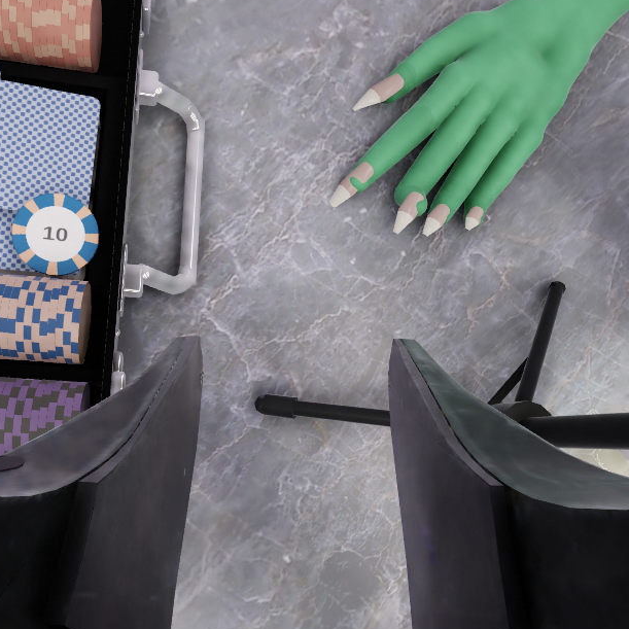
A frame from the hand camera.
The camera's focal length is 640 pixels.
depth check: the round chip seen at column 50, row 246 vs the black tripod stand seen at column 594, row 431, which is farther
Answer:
The round chip
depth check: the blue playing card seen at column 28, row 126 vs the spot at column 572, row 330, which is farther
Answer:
The spot at column 572, row 330
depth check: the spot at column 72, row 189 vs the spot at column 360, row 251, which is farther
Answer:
The spot at column 360, row 251
